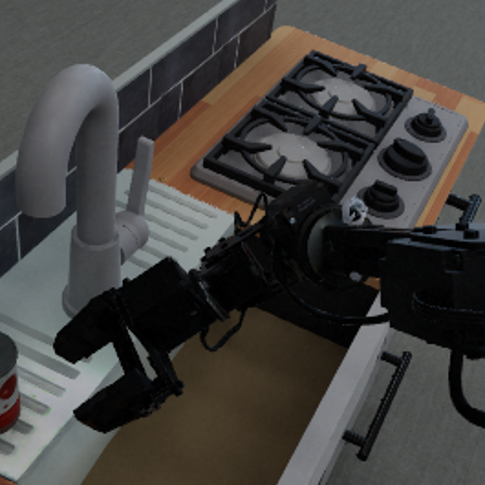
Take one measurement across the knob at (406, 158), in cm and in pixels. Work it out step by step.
Actual size ~ 4.6 cm
Edge pixels: (386, 148), (426, 168)
Size in the image = sqrt((426 - 386)**2 + (168 - 148)**2) = 45 px
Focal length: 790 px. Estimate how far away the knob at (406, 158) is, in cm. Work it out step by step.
Depth = focal length * actual size / size in the image = 790 * 4.6 / 45 = 80.8 cm
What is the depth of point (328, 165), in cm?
79.3
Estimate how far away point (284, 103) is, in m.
0.85
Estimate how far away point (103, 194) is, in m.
0.54
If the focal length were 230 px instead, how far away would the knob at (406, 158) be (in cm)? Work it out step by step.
Depth = focal length * actual size / size in the image = 230 * 4.6 / 45 = 23.5 cm
